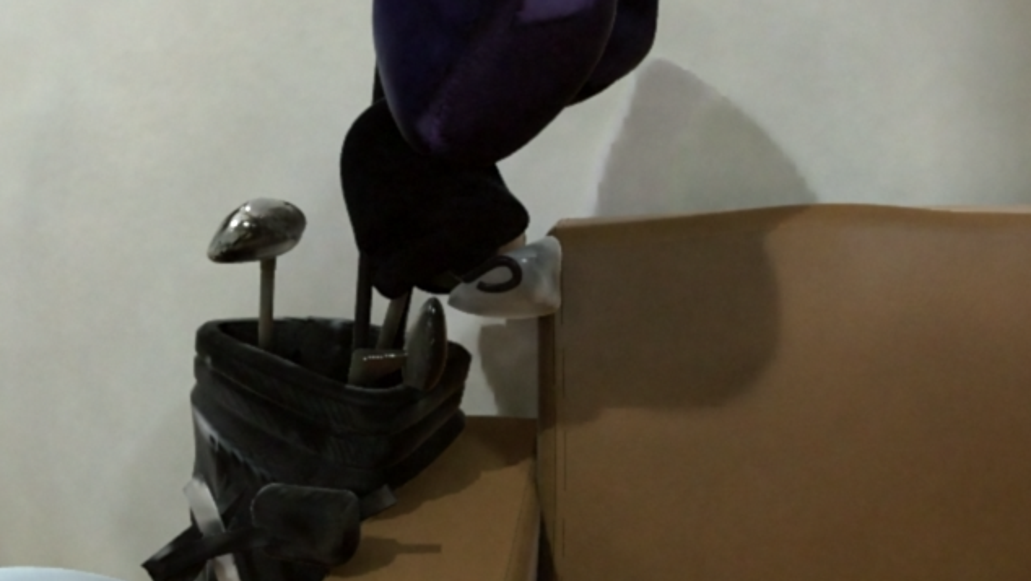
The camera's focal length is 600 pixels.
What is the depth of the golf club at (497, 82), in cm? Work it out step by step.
Actual size ≈ 9.5 cm
Edges: (375, 59), (574, 97)
Size in pixels = √((574 - 375)² + (97 - 59)²) = 203 px
Depth = focal length · actual size / size in pixels = 600 · 9.5 / 203 = 28.1 cm
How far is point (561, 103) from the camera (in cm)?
27.2
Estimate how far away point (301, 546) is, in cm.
25.8
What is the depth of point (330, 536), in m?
0.253
